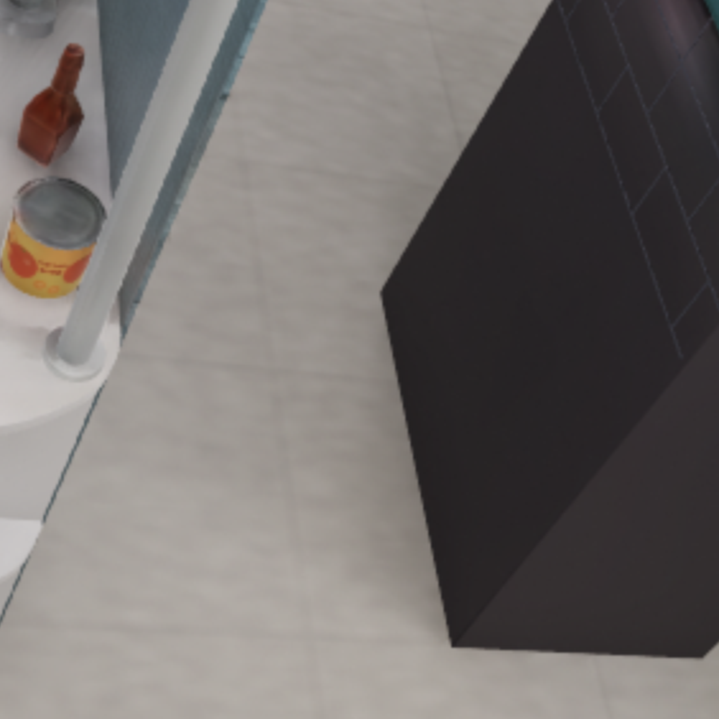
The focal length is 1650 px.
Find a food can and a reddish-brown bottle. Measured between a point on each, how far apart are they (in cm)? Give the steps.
Food can: at (52, 248), depth ≈ 108.0 cm
Reddish-brown bottle: at (52, 131), depth ≈ 117.4 cm
Difference across the image ≈ 7.8 cm
Depth difference = 117.4 − 108.0 = 9.4 cm
Total distance = √(difference across the image² + depth difference²) = √(7.8² + 9.4²) = 12.2 cm
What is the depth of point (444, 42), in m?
2.29
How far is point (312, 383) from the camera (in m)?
1.79
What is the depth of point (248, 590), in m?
1.59
